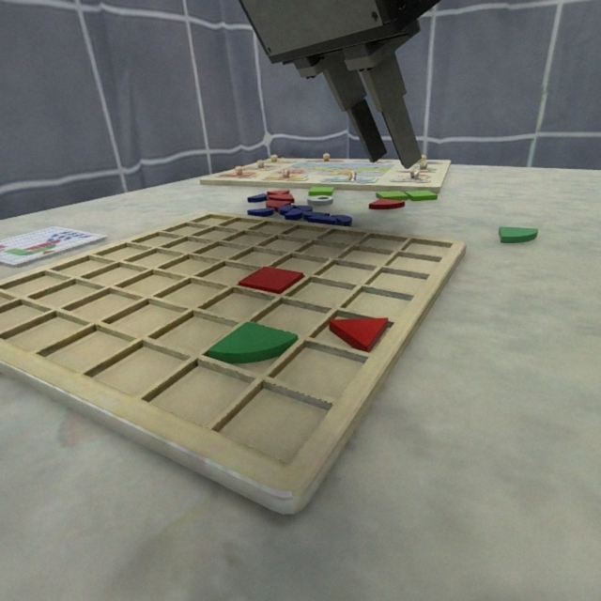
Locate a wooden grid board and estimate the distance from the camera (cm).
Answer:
(102, 333), 17.8 cm

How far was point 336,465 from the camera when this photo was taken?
11.4 cm

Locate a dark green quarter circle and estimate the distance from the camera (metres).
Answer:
(273, 342), 0.157 metres

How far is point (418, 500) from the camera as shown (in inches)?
4.05

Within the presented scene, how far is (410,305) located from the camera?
0.185m

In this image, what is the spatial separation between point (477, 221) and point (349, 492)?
285mm

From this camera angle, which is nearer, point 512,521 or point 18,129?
point 512,521

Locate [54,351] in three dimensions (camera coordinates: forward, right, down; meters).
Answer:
(0.165, -0.098, 0.020)

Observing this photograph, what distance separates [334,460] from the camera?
0.374ft

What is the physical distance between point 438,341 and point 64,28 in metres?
0.475

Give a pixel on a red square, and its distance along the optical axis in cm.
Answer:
(288, 278), 21.4 cm

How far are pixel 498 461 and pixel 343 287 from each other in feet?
0.380

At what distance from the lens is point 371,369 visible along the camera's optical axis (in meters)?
0.142

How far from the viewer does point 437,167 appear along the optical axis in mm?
551

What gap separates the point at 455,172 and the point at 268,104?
1.121 ft

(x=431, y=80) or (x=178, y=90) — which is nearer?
(x=178, y=90)

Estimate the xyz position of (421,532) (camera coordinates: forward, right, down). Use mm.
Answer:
(95, 28, 53)

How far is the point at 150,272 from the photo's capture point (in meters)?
0.237

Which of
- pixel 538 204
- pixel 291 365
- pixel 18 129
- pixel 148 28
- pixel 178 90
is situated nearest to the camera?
pixel 291 365

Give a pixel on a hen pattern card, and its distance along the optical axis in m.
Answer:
(41, 246), 0.302 m

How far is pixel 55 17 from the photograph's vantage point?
0.405 m
